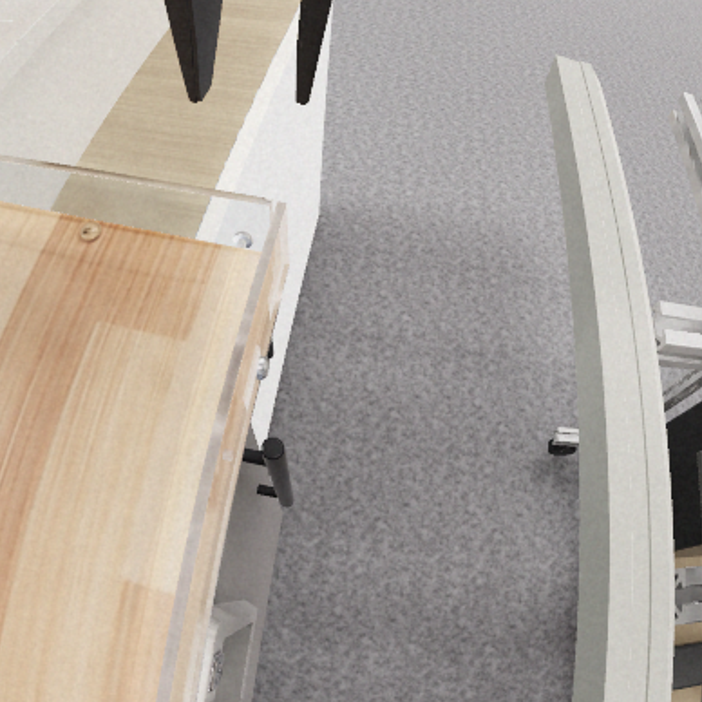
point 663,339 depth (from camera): 19.0 cm
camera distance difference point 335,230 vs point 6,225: 74.3 cm
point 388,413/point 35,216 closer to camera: point 35,216
